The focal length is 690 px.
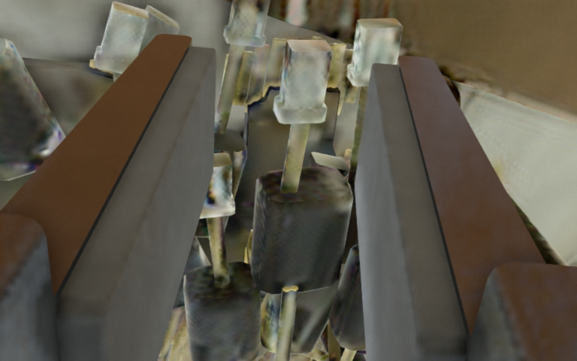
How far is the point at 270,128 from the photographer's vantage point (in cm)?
14.3

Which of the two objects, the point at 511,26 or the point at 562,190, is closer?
the point at 511,26

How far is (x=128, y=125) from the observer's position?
61mm

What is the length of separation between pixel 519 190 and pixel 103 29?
4.33 inches

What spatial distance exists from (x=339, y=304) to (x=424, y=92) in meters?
0.066

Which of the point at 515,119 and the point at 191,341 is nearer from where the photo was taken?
the point at 191,341

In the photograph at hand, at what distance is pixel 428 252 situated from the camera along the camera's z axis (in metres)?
0.049

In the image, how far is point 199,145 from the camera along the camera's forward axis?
75mm

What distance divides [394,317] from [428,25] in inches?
3.99

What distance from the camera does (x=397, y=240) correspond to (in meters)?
0.051

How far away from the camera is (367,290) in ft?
0.220

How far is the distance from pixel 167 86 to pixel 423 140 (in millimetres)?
26

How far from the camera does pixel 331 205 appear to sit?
0.375 feet

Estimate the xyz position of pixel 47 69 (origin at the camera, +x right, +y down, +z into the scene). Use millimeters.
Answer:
(-43, -20, 124)

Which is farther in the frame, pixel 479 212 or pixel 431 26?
pixel 431 26

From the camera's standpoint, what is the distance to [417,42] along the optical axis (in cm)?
14.2

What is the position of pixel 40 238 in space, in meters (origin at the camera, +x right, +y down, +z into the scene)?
(-0.014, 0.003, 0.038)
